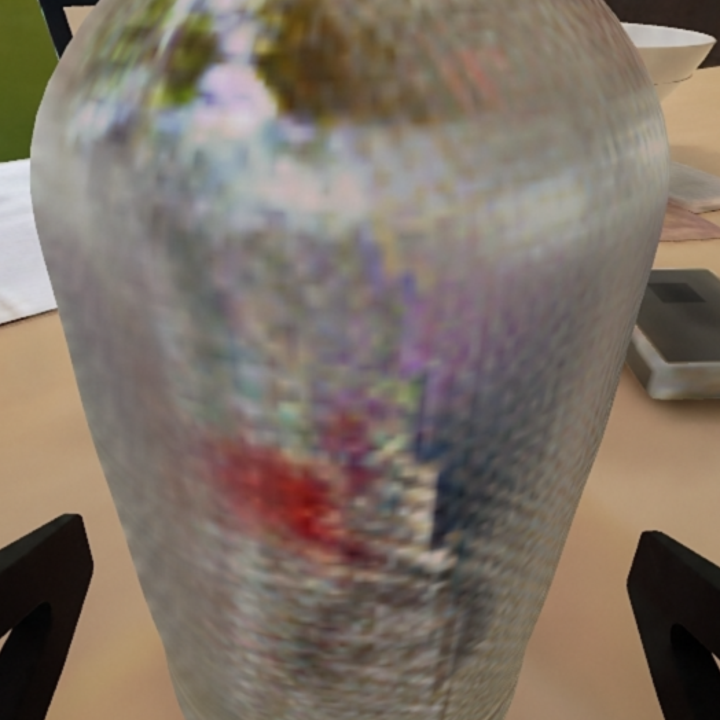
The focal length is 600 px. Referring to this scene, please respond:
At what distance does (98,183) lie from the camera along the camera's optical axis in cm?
4.0

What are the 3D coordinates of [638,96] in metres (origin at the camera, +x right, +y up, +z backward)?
(0.021, 0.020, -0.045)

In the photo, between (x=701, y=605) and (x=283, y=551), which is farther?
(x=701, y=605)

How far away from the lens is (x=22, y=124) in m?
0.967

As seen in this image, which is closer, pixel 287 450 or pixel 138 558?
pixel 287 450

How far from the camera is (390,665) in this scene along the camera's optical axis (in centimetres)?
6.3

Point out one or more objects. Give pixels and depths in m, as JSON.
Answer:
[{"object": "small grey-white paper slip", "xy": [686, 186], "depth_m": 0.495}, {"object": "pinkish brown paper slip", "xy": [702, 228], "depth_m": 0.421}]

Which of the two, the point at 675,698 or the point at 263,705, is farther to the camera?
the point at 675,698

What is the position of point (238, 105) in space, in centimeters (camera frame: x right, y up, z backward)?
(-0.8, 1.6, -3.7)

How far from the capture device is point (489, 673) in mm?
74

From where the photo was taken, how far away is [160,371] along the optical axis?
0.147ft

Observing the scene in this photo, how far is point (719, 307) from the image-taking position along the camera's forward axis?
294 millimetres

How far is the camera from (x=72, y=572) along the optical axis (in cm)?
10.3

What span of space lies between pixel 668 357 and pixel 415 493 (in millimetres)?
246

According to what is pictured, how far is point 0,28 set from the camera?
2.941 feet

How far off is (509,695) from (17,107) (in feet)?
3.744

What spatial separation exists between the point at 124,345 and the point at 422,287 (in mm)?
24
